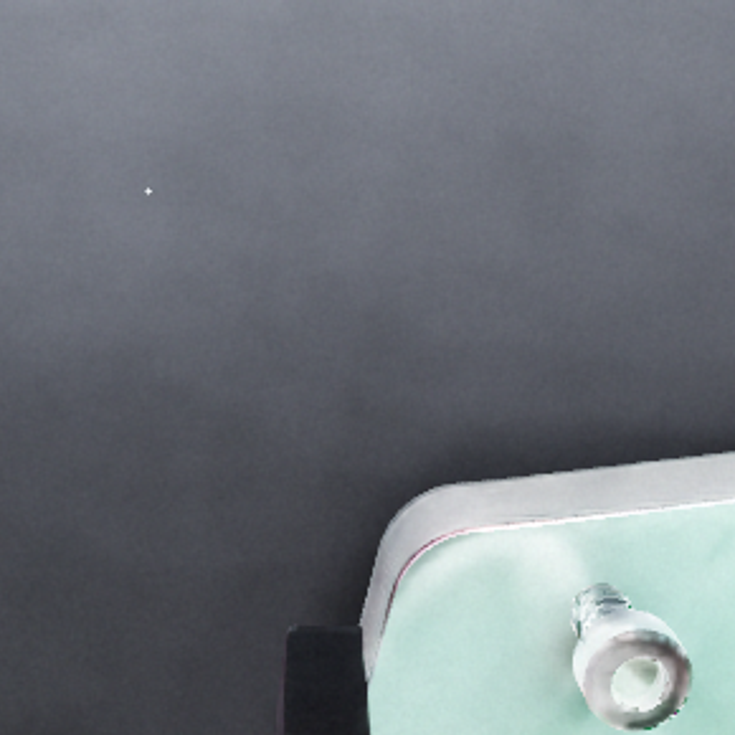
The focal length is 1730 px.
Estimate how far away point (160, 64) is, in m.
0.213
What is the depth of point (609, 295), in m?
0.223
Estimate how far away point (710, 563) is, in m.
0.212
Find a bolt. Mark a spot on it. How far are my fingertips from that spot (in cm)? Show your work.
Where the fingertips would meet: at (565, 725), depth ≈ 17.1 cm
Bolt: at (634, 657), depth ≈ 19.0 cm
Forward = object depth - fingertip depth = 19.0 - 17.1 = 1.9 cm
Right of the fingertips ≈ 1.0 cm
Down from the fingertips ≈ -0.6 cm
Distance = sqrt(forward^2 + right^2 + down^2) = sqrt(1.9^2 + 1.0^2 + (-0.6)^2) = 2.2 cm
